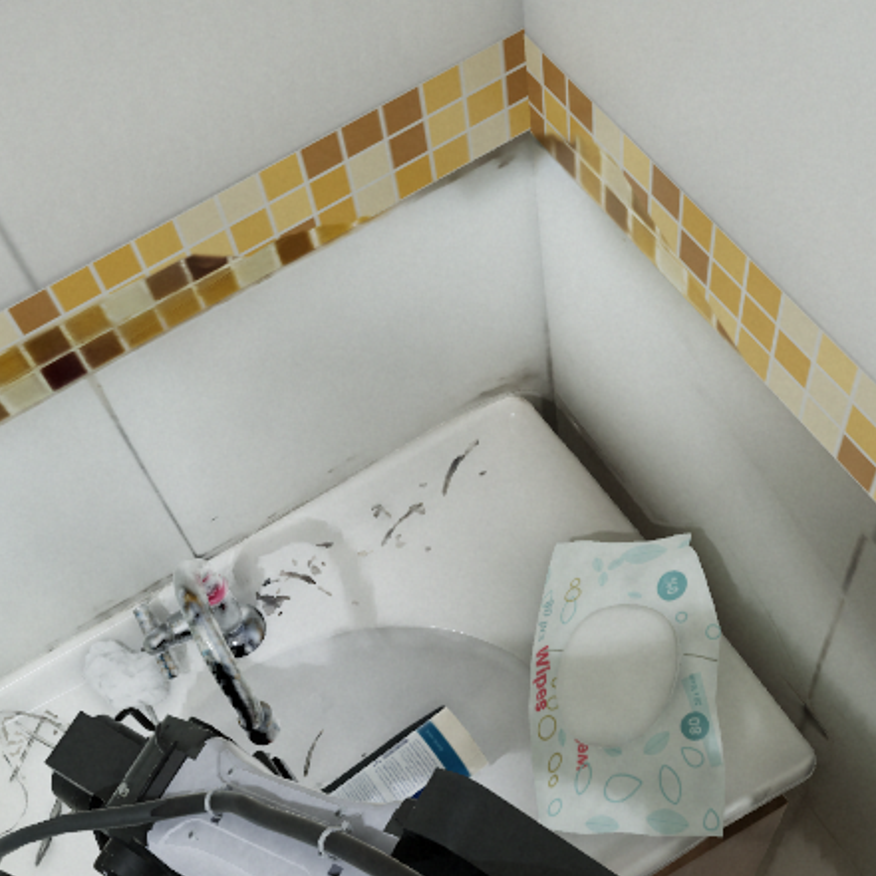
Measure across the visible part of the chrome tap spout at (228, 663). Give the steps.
True span ≈ 11.6 cm
Edge pixels: (186, 560), (262, 744)
Apparent span = sqrt((262 - 186)^2 + (744 - 560)^2) = 199 px
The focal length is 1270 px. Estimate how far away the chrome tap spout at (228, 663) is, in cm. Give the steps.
Depth = focal length * true span / apparent span = 1270 * 11.6 / 199 = 74.0 cm
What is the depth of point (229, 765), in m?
0.591
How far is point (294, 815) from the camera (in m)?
0.511
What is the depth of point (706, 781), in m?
0.780
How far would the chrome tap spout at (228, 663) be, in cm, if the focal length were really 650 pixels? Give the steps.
Depth = focal length * true span / apparent span = 650 * 11.6 / 199 = 37.9 cm
